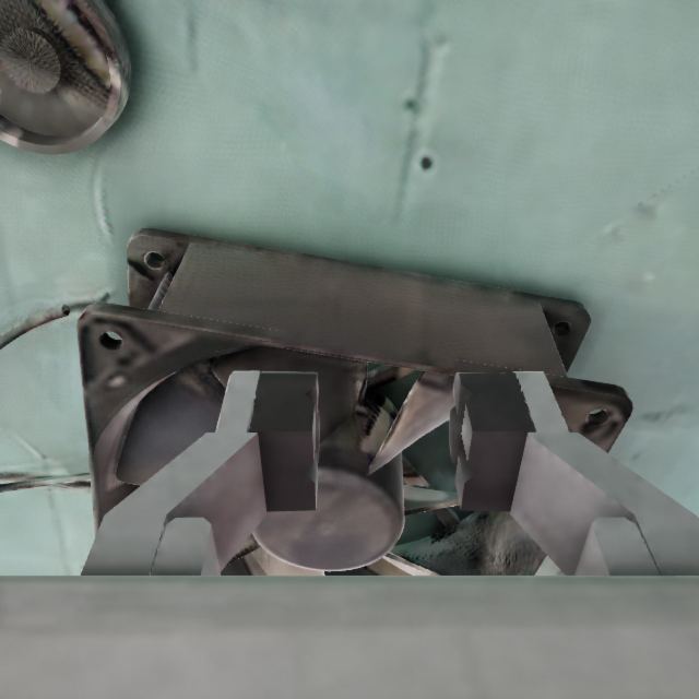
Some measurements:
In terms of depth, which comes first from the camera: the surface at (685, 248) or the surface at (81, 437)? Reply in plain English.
Looks like the surface at (685, 248).

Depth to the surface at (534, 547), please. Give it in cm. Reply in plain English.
Looks like 17.6 cm.

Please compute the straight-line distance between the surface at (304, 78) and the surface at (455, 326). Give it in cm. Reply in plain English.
Best guess: 6.4 cm.

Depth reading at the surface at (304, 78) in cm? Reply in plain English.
The surface at (304, 78) sits about 13.8 cm away.

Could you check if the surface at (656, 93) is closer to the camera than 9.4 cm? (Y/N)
N

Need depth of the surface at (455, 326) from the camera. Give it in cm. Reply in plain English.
14.8 cm, roughly.

